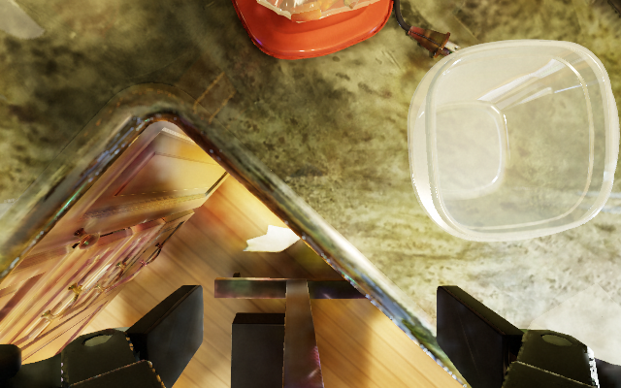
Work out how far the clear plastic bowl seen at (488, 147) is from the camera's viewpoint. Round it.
~13 in

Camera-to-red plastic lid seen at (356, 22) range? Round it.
~12 in

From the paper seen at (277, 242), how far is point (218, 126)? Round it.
~38 in

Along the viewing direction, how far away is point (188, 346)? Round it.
~4 in

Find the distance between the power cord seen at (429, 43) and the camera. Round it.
~12 in

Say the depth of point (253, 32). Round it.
~11 in

